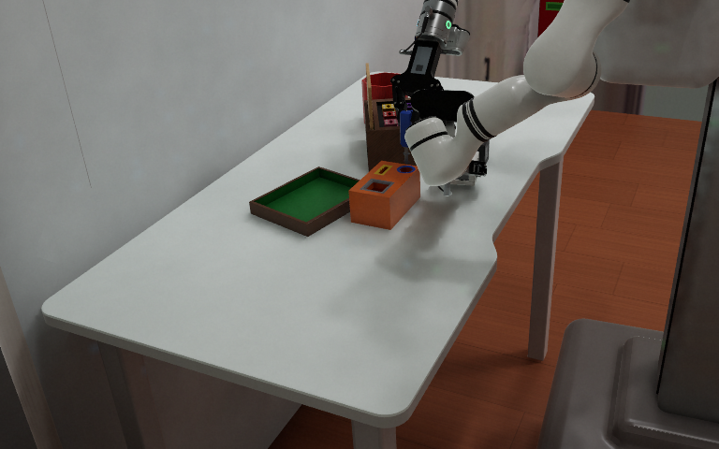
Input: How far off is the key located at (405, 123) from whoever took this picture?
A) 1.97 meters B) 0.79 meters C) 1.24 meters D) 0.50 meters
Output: C
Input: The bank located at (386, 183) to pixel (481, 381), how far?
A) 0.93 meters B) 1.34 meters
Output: A
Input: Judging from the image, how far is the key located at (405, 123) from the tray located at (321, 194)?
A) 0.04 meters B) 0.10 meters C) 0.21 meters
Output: C
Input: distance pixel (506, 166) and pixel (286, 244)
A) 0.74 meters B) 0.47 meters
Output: B
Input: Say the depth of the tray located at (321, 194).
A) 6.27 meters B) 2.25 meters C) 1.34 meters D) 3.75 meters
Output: C
